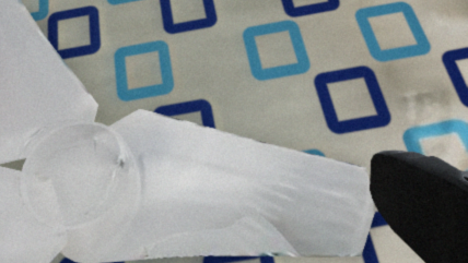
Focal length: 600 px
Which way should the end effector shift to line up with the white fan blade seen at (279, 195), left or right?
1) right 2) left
1
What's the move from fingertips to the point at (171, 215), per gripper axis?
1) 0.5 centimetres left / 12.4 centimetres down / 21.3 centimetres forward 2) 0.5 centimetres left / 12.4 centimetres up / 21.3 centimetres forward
1
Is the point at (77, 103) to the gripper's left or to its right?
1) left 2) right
1
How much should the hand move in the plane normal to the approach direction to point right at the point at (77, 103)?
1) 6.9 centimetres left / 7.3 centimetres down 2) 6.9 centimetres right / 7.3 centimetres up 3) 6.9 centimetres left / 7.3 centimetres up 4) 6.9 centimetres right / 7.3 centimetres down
1
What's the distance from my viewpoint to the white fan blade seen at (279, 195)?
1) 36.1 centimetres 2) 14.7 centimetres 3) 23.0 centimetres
1
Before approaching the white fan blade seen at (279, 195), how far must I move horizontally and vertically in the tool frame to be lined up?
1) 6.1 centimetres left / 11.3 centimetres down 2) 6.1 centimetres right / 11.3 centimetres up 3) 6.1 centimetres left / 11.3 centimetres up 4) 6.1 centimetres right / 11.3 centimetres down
4
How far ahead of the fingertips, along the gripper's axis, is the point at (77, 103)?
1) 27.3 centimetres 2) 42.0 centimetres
1
